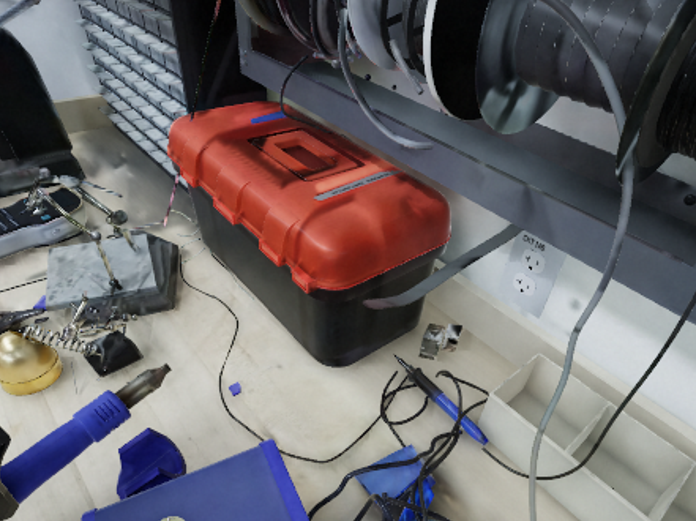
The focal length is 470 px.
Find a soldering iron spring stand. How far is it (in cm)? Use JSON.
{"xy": [104, 363], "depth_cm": 60.5}
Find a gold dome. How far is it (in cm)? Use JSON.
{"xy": [27, 387], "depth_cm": 57.1}
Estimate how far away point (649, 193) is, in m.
0.478
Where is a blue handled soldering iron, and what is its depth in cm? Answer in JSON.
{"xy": [417, 374], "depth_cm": 63.2}
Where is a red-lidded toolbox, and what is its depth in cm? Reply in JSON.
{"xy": [281, 237], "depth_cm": 53.7}
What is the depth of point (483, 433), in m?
0.589
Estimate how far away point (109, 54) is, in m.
1.001
